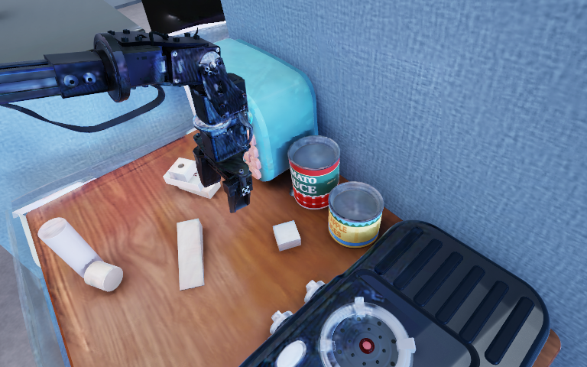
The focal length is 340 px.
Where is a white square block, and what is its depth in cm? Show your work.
Position in the image: (283, 238)
Endpoints: (283, 223), (290, 247)
Apparent span = sqrt((290 - 283)^2 + (247 - 223)^2) = 25 px
Actual span ≈ 3.3 cm
Distance from the camera = focal length * actual span / apparent span = 340 * 3.3 / 25 = 44.9 cm
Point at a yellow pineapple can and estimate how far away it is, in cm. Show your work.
Position in the image: (355, 215)
Endpoints: (355, 181), (355, 249)
Apparent span = 249 - 181 = 68 px
Actual span ≈ 8.5 cm
Distance from the camera = focal length * actual span / apparent span = 340 * 8.5 / 68 = 42.5 cm
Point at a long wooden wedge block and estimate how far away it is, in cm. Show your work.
Position in the image: (189, 263)
Endpoints: (189, 220), (192, 288)
Apparent span = sqrt((192 - 189)^2 + (288 - 220)^2) = 68 px
Actual span ≈ 9.2 cm
Distance from the camera = focal length * actual span / apparent span = 340 * 9.2 / 68 = 46.0 cm
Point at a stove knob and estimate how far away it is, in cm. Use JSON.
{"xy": [278, 316], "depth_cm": 34.5}
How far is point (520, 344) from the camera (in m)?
0.30
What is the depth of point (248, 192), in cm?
36.8
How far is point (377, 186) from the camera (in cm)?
46.4
